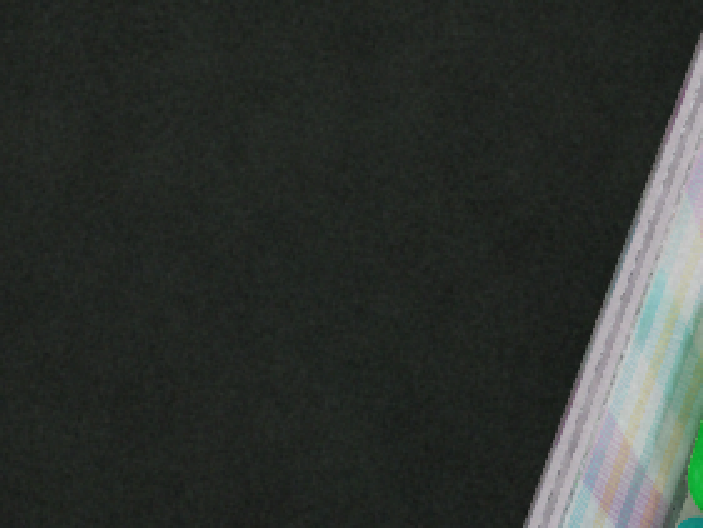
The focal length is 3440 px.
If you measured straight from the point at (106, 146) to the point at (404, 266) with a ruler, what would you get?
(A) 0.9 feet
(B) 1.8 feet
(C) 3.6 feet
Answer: B
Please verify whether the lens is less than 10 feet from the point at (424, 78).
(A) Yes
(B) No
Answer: B
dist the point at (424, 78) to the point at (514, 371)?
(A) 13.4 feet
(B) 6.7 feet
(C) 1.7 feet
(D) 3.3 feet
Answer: C
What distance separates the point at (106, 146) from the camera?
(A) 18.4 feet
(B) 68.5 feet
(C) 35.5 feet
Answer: A
